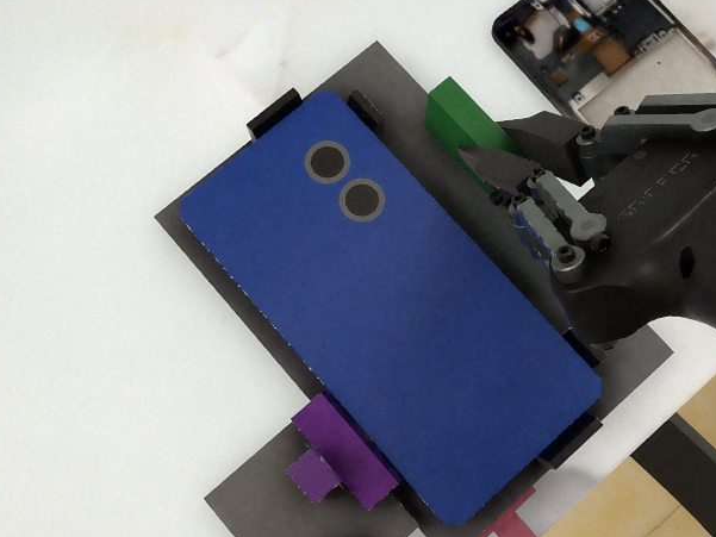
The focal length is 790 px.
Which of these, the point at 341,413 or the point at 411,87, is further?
the point at 411,87

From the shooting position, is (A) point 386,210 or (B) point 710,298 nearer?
(B) point 710,298

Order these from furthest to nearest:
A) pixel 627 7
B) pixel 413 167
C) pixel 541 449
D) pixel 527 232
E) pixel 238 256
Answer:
pixel 627 7
pixel 413 167
pixel 238 256
pixel 541 449
pixel 527 232

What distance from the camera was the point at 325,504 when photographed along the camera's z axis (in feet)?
1.011

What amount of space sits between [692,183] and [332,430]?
157mm

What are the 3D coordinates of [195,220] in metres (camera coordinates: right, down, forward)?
(-0.066, -0.019, 0.327)

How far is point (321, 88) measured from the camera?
0.357 meters

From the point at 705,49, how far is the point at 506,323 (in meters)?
0.176

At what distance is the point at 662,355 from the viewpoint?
325 millimetres

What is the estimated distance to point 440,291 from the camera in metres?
0.318

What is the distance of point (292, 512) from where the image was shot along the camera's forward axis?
0.308 meters

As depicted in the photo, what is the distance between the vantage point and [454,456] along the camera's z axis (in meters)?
0.302

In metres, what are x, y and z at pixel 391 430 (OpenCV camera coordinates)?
(0.013, 0.063, 0.305)

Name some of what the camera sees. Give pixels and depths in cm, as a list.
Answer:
- blue phone cover (369, 229): 32.4 cm
- black chair (707, 492): 53.9 cm
- purple block (313, 487): 28.1 cm

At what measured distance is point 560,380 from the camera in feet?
1.011

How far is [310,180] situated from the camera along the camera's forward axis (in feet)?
1.082

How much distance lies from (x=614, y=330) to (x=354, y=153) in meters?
0.144

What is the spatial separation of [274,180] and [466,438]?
131 mm
